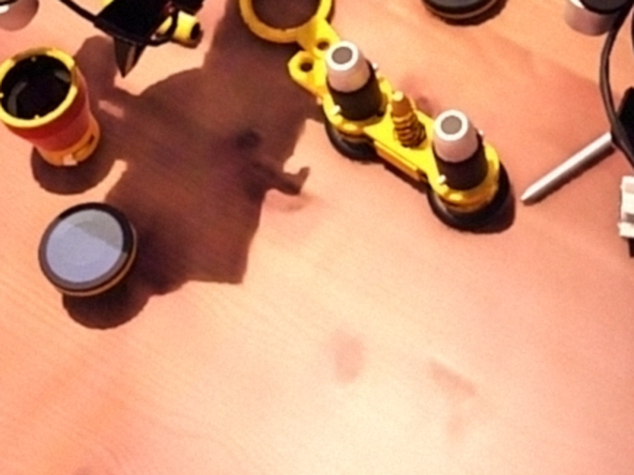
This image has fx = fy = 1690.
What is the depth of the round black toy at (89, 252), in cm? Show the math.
Real size ≈ 5.2 cm
Edges: (52, 285), (127, 219)
Size in the image = sqrt((127 - 52)^2 + (285 - 219)^2) = 100 px
Distance from the camera = focal length * real size / size in the image = 1690 * 5.2 / 100 = 87.9 cm
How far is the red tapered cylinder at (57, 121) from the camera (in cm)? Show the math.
Real size ≈ 7.4 cm
Edges: (13, 55), (83, 160)
Size in the image = sqrt((83 - 13)^2 + (160 - 55)^2) = 126 px
Distance from the camera = focal length * real size / size in the image = 1690 * 7.4 / 126 = 99.3 cm
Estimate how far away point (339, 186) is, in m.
0.94
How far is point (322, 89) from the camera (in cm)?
93.8
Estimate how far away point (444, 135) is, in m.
0.86
